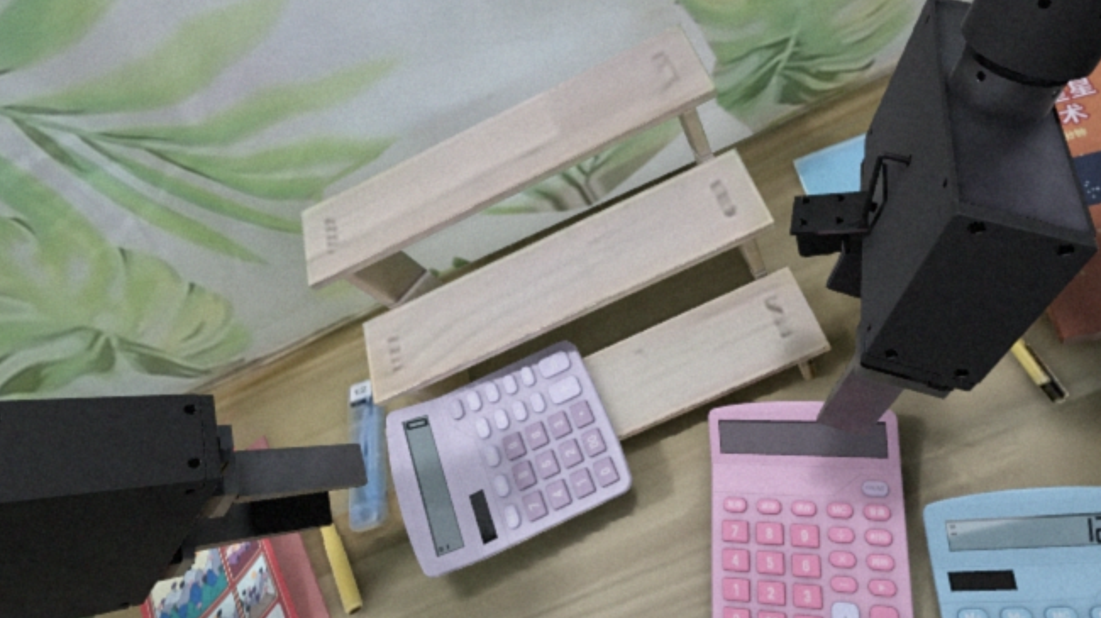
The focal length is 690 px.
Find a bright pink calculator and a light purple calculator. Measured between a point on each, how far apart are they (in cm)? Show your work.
Bright pink calculator: pixel (769, 522), depth ≈ 44.1 cm
Light purple calculator: pixel (529, 481), depth ≈ 46.0 cm
Offset across the image ≈ 15.7 cm
Depth offset = 46.0 - 44.1 = 1.9 cm
Total distance = √(offset across the image² + depth offset²) = √(15.7² + 1.9²) = 15.8 cm
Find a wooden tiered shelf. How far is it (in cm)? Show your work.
Location: (622, 100)
Edges: (371, 387), (760, 194)
Span in pixels = √((760 - 371)² + (387 - 194)²) = 434 px
Actual span ≈ 29.8 cm
Distance from the camera = focal length · actual span / span in pixels = 690 · 29.8 / 434 = 47.4 cm
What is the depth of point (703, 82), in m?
0.44
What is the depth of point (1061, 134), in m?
0.25
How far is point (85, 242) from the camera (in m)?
0.49
